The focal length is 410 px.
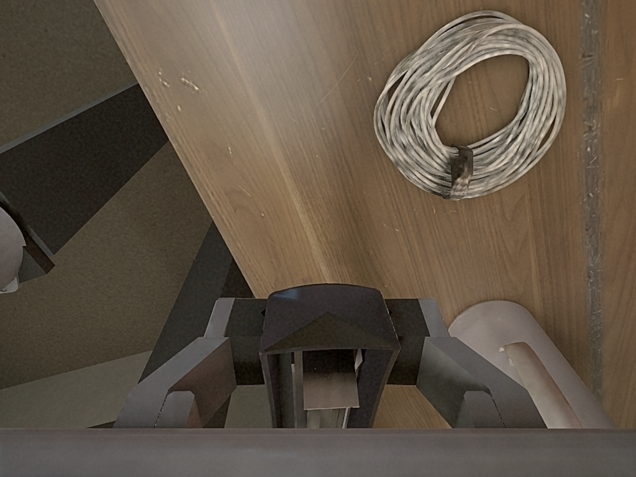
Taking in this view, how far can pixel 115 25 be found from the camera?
1.356 feet

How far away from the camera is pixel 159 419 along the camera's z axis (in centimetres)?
7.8

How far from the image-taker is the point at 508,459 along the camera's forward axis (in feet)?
0.207

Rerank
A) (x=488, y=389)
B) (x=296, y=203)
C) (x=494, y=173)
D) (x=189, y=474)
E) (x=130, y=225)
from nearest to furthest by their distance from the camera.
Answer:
(x=189, y=474), (x=488, y=389), (x=494, y=173), (x=296, y=203), (x=130, y=225)

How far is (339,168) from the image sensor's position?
0.493m

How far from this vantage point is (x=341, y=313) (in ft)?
0.316

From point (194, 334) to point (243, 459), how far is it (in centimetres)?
91.4

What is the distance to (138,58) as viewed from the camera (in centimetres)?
42.9

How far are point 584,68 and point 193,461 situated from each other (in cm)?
52.7

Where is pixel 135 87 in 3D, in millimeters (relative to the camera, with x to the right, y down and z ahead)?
(-412, -341, 915)

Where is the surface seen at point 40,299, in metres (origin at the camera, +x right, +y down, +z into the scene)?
(-1.176, 0.257, 1.718)

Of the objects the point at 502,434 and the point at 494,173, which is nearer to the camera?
the point at 502,434

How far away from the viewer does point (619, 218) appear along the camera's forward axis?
53.0 cm

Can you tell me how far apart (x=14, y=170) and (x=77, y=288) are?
1327 mm

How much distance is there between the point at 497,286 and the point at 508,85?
283 millimetres

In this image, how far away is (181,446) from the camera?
2.58 inches

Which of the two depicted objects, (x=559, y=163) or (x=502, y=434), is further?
(x=559, y=163)
